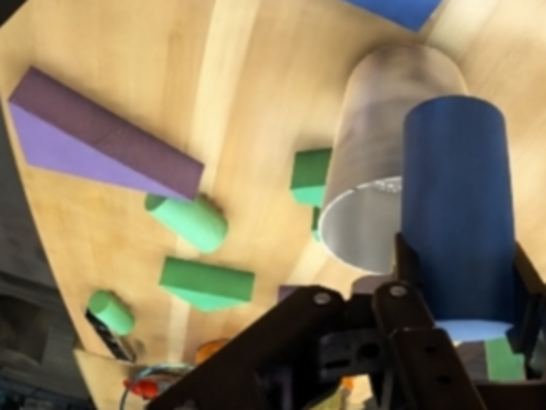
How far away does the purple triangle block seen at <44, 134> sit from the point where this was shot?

Depth: 0.357 m.

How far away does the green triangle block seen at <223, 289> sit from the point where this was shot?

Depth: 0.554 m.

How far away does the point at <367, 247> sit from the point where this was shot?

Depth: 0.300 m.

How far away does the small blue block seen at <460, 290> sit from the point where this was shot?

Depth: 0.130 m.

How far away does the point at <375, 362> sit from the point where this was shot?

Depth: 0.118 m.

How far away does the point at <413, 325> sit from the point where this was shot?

Depth: 0.104 m.

